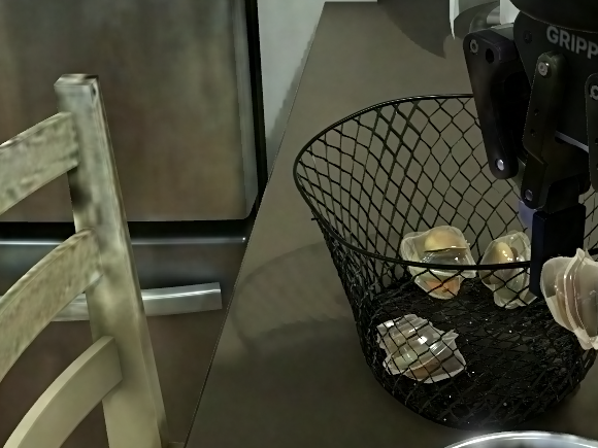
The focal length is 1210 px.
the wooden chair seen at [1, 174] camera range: 35.0 in
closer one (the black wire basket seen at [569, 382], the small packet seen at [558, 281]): The small packet
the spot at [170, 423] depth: 55.8 in
